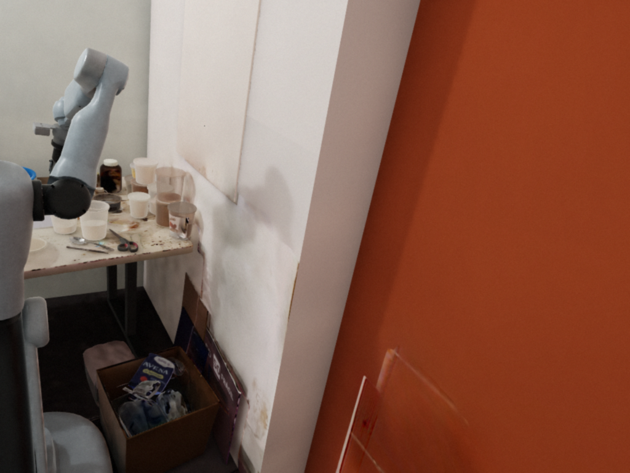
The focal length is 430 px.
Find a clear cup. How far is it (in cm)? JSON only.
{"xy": [91, 222], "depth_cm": 161.9}
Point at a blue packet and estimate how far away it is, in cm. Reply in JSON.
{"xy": [154, 365], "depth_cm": 180.0}
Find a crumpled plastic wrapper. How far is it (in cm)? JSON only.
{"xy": [165, 401], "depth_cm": 173.3}
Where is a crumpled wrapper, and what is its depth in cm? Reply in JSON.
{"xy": [146, 390], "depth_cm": 171.1}
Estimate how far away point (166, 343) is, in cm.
232.9
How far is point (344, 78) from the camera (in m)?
1.047
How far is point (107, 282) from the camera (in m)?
2.463
